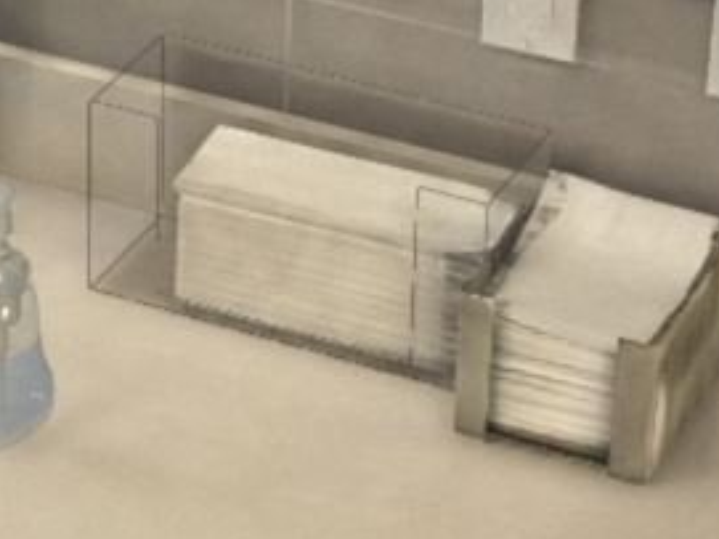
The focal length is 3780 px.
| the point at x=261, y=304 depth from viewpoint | 8.8 ft |
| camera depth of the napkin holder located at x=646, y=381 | 8.2 ft |
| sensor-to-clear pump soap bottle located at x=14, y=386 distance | 8.3 ft |
